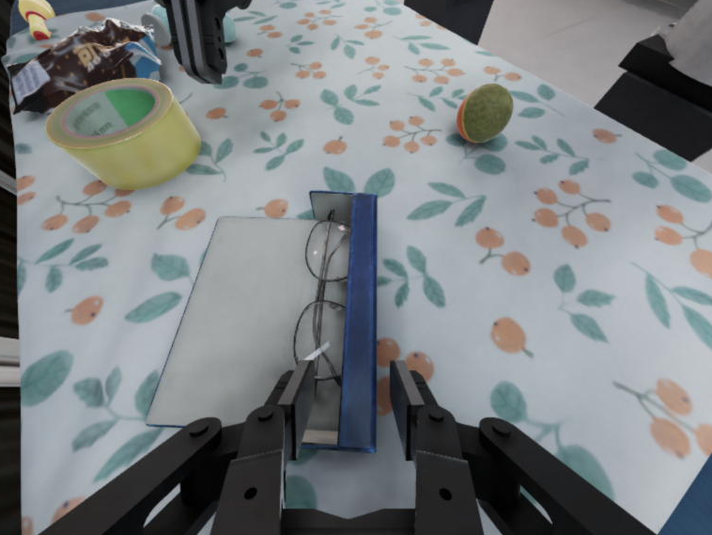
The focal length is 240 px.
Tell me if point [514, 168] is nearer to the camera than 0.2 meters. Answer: no
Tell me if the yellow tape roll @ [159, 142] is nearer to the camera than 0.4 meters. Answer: yes
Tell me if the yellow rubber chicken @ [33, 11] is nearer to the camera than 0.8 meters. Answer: yes
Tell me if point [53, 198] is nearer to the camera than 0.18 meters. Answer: no
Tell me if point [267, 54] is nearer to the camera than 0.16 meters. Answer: no
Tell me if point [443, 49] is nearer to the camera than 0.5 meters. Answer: yes
